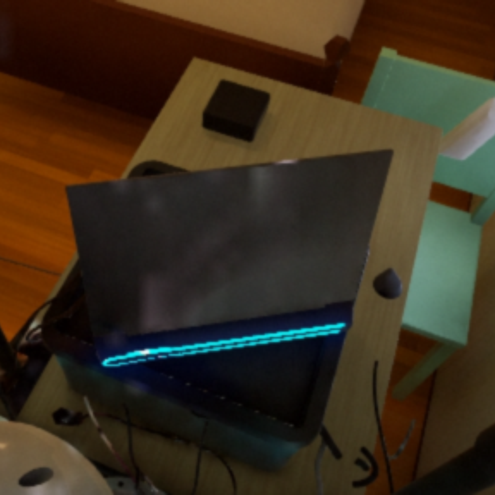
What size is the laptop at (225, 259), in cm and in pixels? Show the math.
Real span ≈ 34.8 cm
Endpoints: (82, 276), (369, 243)
Span in pixels = sqrt((369 - 82)^2 + (276 - 243)^2) = 289 px
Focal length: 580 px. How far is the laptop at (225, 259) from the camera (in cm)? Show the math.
Distance = focal length * real span / span in pixels = 580 * 34.8 / 289 = 69.8 cm
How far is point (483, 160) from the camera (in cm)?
146.8
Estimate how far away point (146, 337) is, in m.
0.749
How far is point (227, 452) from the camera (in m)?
0.878
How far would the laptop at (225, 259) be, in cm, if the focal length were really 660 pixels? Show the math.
Distance = focal length * real span / span in pixels = 660 * 34.8 / 289 = 79.5 cm
